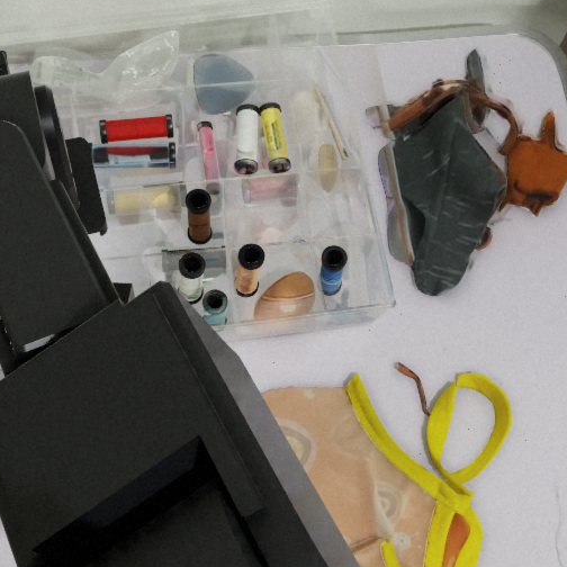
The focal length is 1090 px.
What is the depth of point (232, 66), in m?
0.865
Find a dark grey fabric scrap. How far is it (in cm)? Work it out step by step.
Location: (456, 188)
Edges: (403, 133), (471, 257)
Apparent size = √((471 − 403)² + (257 − 133)²) = 141 px
Physical size ≈ 11.5 cm
Depth = focal length × physical size ÷ apparent size = 1090 × 11.5 ÷ 141 = 88.9 cm
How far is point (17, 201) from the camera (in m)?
0.499
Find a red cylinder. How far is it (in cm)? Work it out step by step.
Location: (118, 129)
Edges: (100, 132), (173, 125)
Apparent size = √((173 − 100)² + (132 − 125)²) = 73 px
Physical size ≈ 5.6 cm
Depth = focal length × physical size ÷ apparent size = 1090 × 5.6 ÷ 73 = 83.6 cm
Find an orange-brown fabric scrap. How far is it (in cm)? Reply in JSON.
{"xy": [551, 171], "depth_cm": 85.6}
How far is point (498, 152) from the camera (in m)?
0.865
